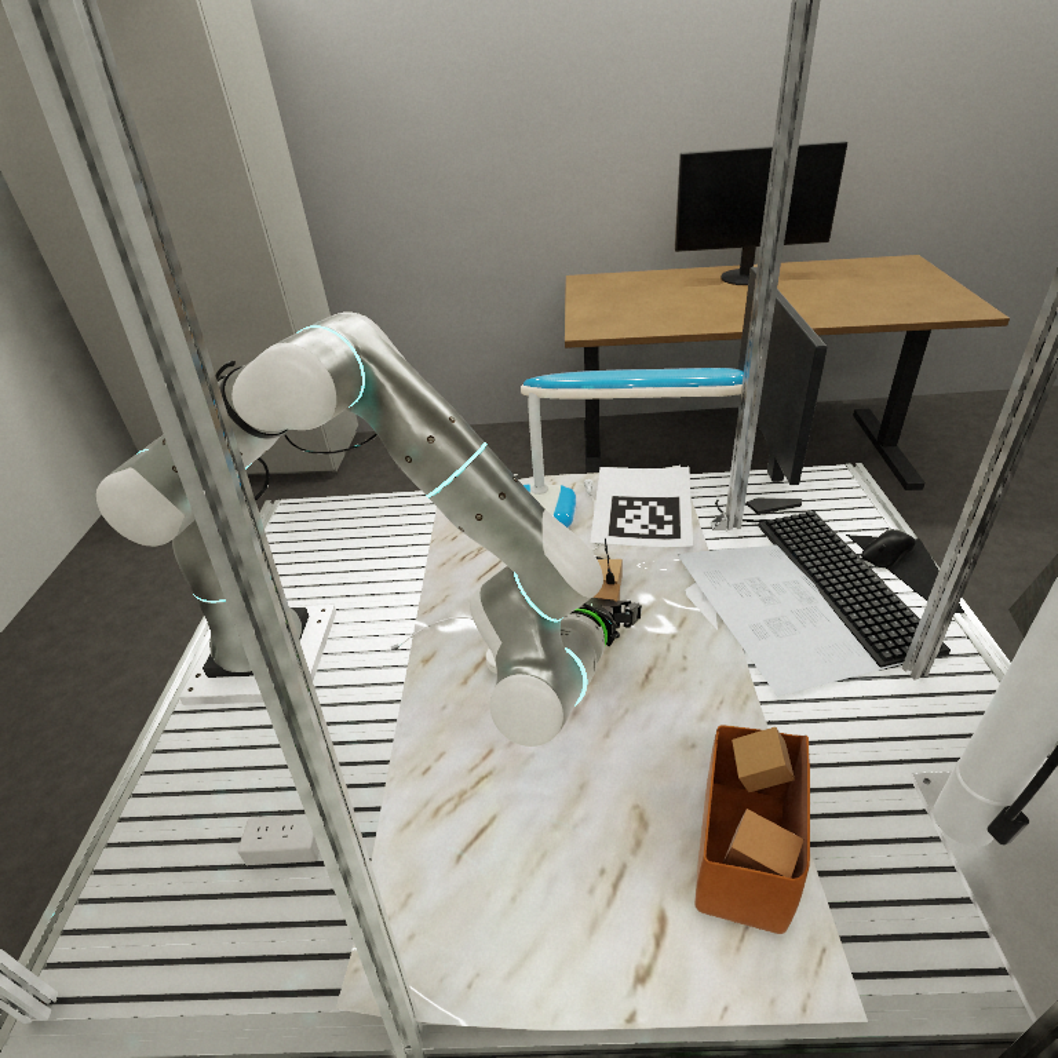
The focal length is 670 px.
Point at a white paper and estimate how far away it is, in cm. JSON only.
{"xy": [664, 509], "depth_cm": 155.5}
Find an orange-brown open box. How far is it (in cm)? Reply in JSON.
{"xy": [763, 860], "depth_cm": 77.2}
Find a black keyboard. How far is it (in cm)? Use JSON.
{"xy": [836, 573], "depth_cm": 132.1}
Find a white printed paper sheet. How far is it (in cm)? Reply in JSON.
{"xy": [790, 619], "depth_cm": 124.4}
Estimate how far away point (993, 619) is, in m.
2.175
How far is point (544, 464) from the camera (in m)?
3.117
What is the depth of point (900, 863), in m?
0.899
